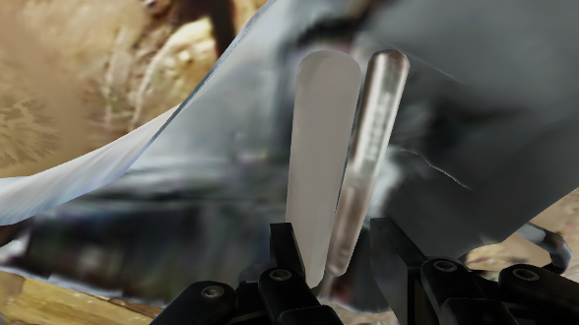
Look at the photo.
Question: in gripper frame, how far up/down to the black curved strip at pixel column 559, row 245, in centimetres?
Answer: down by 3.3cm

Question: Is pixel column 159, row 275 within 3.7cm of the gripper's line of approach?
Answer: no

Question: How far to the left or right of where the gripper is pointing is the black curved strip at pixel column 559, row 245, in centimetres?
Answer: right by 14.0cm

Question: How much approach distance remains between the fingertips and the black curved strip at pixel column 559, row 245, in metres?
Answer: 0.068m

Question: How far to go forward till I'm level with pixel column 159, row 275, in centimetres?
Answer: 3.5cm

